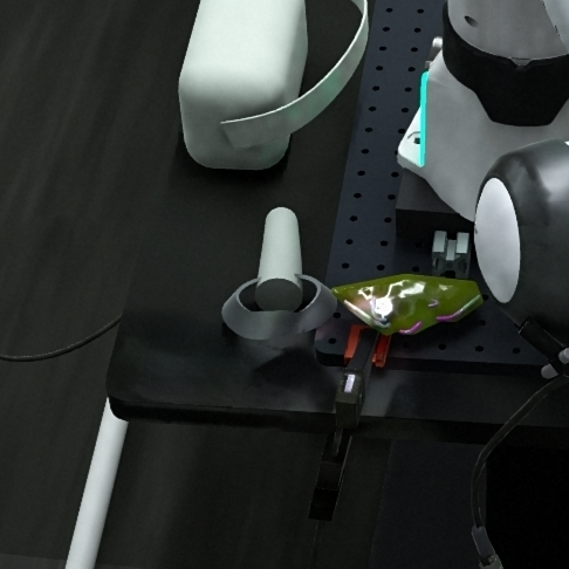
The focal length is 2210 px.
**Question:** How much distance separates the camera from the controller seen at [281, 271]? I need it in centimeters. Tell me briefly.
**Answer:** Somewhere near 156 centimeters.

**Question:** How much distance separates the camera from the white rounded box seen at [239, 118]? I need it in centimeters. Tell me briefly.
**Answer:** Somewhere near 164 centimeters.

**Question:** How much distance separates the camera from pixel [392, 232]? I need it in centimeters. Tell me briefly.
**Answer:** Somewhere near 161 centimeters.

